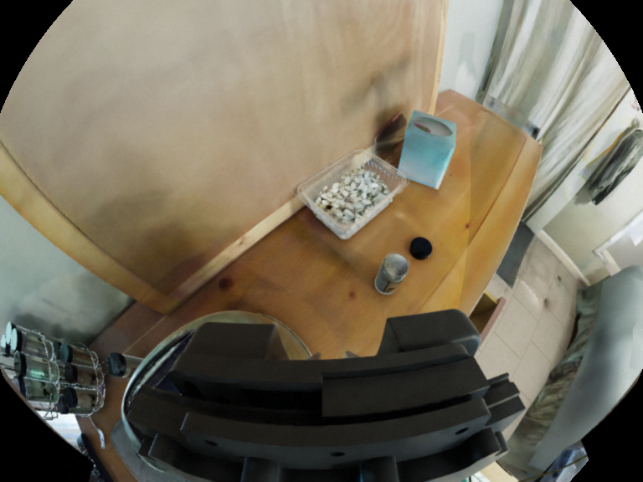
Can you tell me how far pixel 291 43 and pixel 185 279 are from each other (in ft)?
1.383

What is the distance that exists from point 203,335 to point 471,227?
547mm

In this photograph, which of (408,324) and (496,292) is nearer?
(408,324)

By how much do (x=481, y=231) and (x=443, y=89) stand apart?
30.98 inches

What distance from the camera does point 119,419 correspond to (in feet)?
0.891

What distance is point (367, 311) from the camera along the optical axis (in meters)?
0.387

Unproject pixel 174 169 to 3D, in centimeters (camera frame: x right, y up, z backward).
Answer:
(-18.9, 9.2, -25.7)

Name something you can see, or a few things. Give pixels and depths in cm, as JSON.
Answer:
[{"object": "light blue tissue box", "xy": [432, 136], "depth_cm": 41.9}]

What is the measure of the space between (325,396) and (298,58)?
0.369 meters

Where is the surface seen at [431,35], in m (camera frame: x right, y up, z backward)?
(0.270, 0.505, -0.386)

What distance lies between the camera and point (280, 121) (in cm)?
32.5

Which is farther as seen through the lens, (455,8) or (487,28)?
(487,28)

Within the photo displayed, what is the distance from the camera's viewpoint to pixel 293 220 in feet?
1.608

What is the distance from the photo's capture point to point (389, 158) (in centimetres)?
57.1

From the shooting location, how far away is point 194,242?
13.87 inches

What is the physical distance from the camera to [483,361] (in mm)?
1037

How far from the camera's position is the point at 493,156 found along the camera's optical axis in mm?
576

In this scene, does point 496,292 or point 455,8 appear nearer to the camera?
point 455,8
